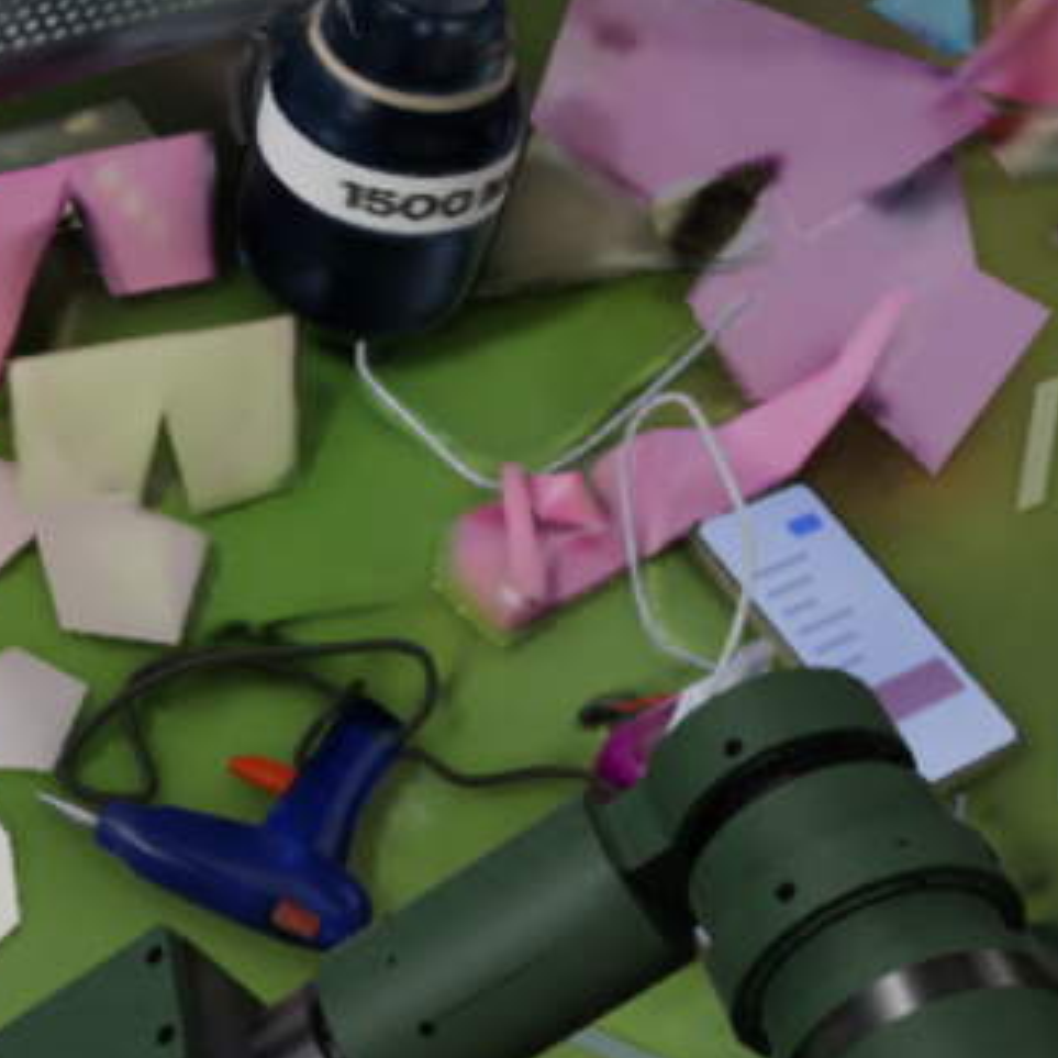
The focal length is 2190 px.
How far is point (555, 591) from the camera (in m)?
0.951
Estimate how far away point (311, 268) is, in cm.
100.0
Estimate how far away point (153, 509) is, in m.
0.932
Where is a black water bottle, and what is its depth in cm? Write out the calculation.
Position in the image: (341, 153)
Endpoints: (237, 136), (497, 215)
Size in the image = sqrt((497 - 237)**2 + (215 - 136)**2) = 272 px
Physical size ~ 12.5 cm
Distance = focal length * physical size / size in the image = 2190 * 12.5 / 272 = 100.6 cm
